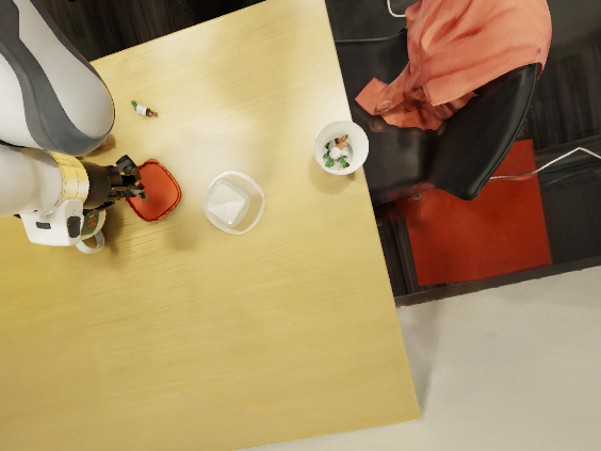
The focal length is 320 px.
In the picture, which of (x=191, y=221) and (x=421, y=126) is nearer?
(x=191, y=221)

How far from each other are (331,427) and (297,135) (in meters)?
0.627

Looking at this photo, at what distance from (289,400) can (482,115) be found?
703mm

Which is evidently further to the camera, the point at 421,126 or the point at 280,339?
the point at 421,126

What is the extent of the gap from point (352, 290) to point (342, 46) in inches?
25.17

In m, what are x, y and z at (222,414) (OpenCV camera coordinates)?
(-0.179, 0.428, 0.710)

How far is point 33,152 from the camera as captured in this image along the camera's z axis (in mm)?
372

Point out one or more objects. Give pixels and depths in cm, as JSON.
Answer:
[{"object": "coral cloth", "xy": [491, 15], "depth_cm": 52.4}, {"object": "clear bowl", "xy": [237, 200], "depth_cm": 58.8}]

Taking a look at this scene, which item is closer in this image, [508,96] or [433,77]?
[508,96]

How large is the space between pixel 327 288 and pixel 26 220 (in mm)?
515

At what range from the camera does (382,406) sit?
68.5 centimetres

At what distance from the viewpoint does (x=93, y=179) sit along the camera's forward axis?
1.494ft

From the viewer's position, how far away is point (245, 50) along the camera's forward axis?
2.085ft

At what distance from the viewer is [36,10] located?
270 mm

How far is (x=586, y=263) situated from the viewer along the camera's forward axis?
1.282 meters

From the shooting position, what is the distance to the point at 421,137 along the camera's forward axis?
0.885 m

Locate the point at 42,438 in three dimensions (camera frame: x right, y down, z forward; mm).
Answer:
(-634, 523, 746)

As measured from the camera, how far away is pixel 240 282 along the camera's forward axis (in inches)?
26.74
